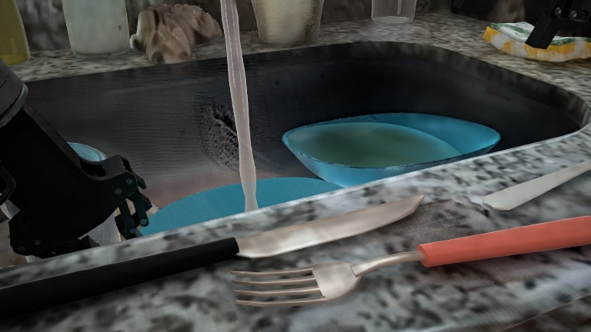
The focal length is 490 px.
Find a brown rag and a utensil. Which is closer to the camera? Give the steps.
Brown rag: at (177, 31), depth ≈ 53.7 cm
Utensil: at (515, 198), depth ≈ 26.5 cm
Depths: 26.5 < 53.7
Answer: utensil
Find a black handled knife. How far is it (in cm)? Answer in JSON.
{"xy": [345, 223], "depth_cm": 24.3}
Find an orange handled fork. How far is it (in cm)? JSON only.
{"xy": [339, 273], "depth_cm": 21.2}
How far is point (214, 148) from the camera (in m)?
0.582
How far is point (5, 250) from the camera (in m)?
0.459
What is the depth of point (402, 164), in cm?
50.9
